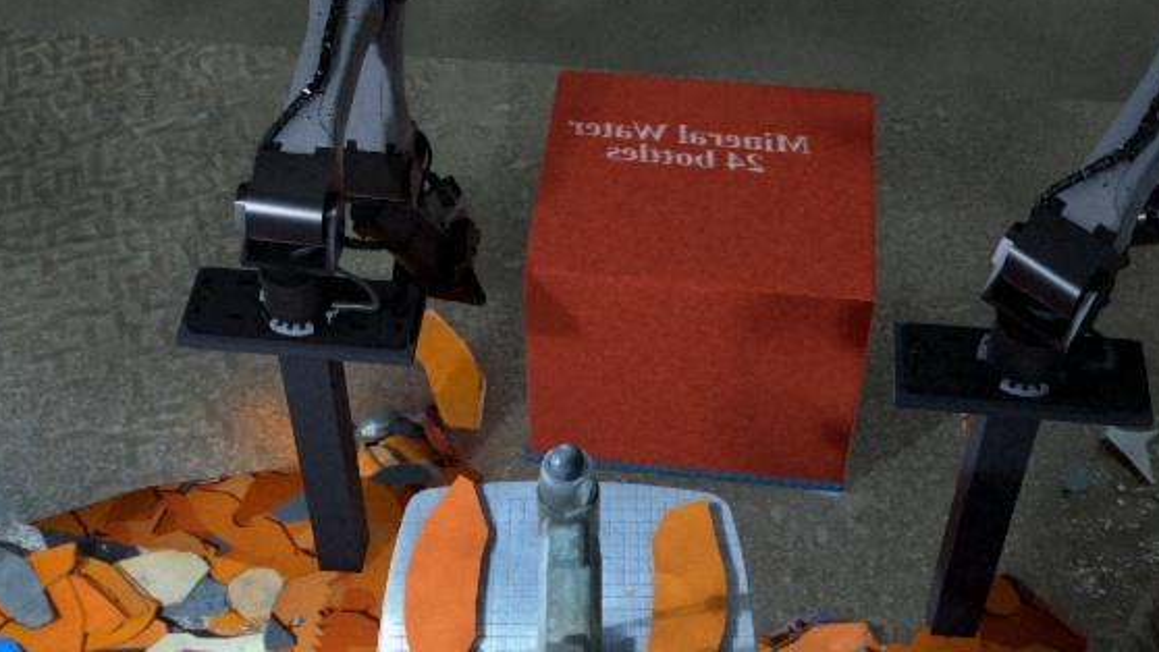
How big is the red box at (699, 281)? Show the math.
Actual size: about 42.9 cm
Opposite edges: (685, 477), (715, 81)
Apparent size = sqrt((715 - 685)^2 + (477 - 81)^2) = 397 px
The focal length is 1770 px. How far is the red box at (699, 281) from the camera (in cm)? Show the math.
Depth = focal length * actual size / apparent size = 1770 * 42.9 / 397 = 191.3 cm
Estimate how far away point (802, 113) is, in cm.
187.6
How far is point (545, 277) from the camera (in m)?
1.730
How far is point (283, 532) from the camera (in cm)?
187.2
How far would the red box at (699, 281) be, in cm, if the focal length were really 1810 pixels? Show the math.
Depth = focal length * actual size / apparent size = 1810 * 42.9 / 397 = 195.6 cm
